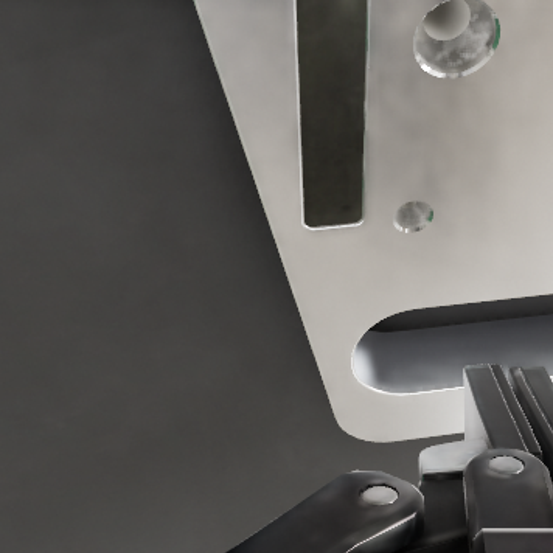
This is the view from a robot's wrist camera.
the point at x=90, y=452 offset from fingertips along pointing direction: 6.3cm
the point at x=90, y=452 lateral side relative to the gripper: Left
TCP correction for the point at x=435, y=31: Left 1.4cm and up 7.0cm
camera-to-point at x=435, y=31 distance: 15.5cm
